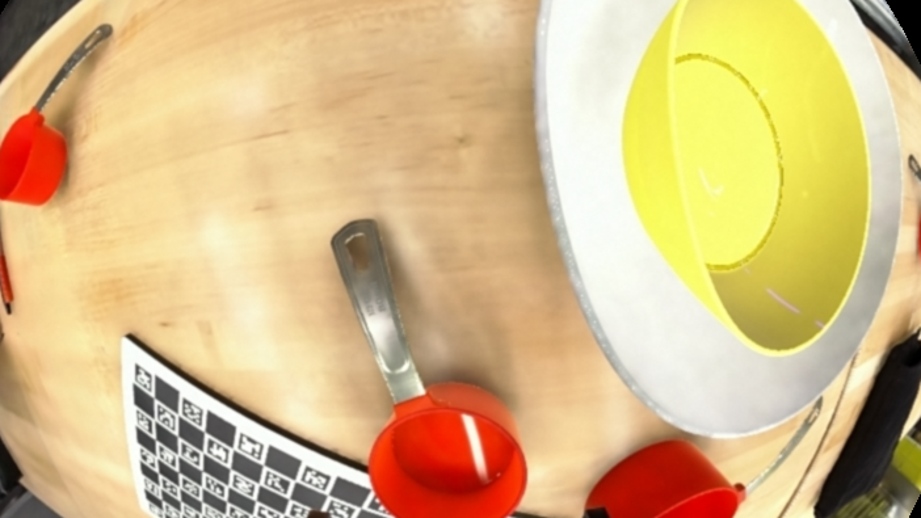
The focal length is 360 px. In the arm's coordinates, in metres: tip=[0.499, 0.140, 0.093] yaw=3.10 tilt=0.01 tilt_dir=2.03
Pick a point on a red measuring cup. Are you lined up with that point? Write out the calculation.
Red measuring cup: at (451, 471)
Spot straight below the gripper: (454, 440)
Offset right in the picture ≈ -0.001 m
Offset up in the picture ≈ -0.017 m
Picture right, in the arm's axes = (cos(yaw), sin(yaw)) = (cos(3.10), sin(3.10)) = (-0.999, 0.042)
Picture up, in the arm's axes = (-sin(yaw), cos(yaw)) = (-0.042, -0.999)
Move = offset right × picture right + offset up × picture up = -0.001 × (-0.999, 0.042) + (-0.017) × (-0.042, -0.999) = (0.002, 0.017) m
Goal = tip + move = (0.499, 0.140) + (0.002, 0.017) = (0.501, 0.157) m
Distance to move = √(0.002² + 0.017²) = 0.017 m
Lined up (within 0.02 m)? 0.017 < 0.02, so yes
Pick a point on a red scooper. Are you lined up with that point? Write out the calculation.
Red scooper: at (678, 513)
Spot straight below the gripper: (454, 440)
Offset right in the picture ≈ 0.155 m
Offset up in the picture ≈ -0.087 m
Picture right, in the arm's axes = (cos(yaw), sin(yaw)) = (cos(3.10), sin(3.10)) = (-0.999, 0.042)
Picture up, in the arm's axes = (-sin(yaw), cos(yaw)) = (-0.042, -0.999)
Move = offset right × picture right + offset up × picture up = 0.155 × (-0.999, 0.042) + (-0.087) × (-0.042, -0.999) = (-0.151, 0.093) m
Goal = tip + move = (0.499, 0.140) + (-0.151, 0.093) = (0.348, 0.233) m
Distance to move = √((-0.151)² + 0.093²) = 0.177 m
Lined up (within 0.02 m)? 0.177 ≥ 0.02, so no
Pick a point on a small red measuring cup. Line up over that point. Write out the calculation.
Small red measuring cup: at (59, 165)
Spot straight below the gripper: (454, 440)
Offset right in the picture ≈ -0.237 m
Offset up in the picture ≈ 0.147 m
Picture right, in the arm's axes = (cos(yaw), sin(yaw)) = (cos(3.10), sin(3.10)) = (-0.999, 0.042)
Picture up, in the arm's axes = (-sin(yaw), cos(yaw)) = (-0.042, -0.999)
Move = offset right × picture right + offset up × picture up = -0.237 × (-0.999, 0.042) + 0.147 × (-0.042, -0.999) = (0.231, -0.157) m
Goal = tip + move = (0.499, 0.140) + (0.231, -0.157) = (0.730, -0.017) m
Distance to move = √(0.231² + (-0.157)²) = 0.279 m
Lined up already (within 0.02 m)? 0.279 ≥ 0.02, so no
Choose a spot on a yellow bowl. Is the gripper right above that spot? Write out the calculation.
Yellow bowl: at (724, 102)
Spot straight below the gripper: (454, 440)
Offset right in the picture ≈ 0.102 m
Offset up in the picture ≈ 0.151 m
Picture right, in the arm's axes = (cos(yaw), sin(yaw)) = (cos(3.10), sin(3.10)) = (-0.999, 0.042)
Picture up, in the arm's axes = (-sin(yaw), cos(yaw)) = (-0.042, -0.999)
Move = offset right × picture right + offset up × picture up = 0.102 × (-0.999, 0.042) + 0.151 × (-0.042, -0.999) = (-0.108, -0.147) m
Goal = tip + move = (0.499, 0.140) + (-0.108, -0.147) = (0.391, -0.007) m
Distance to move = √((-0.108)² + (-0.147)²) = 0.182 m
Lined up (within 0.02 m)? 0.182 ≥ 0.02, so no
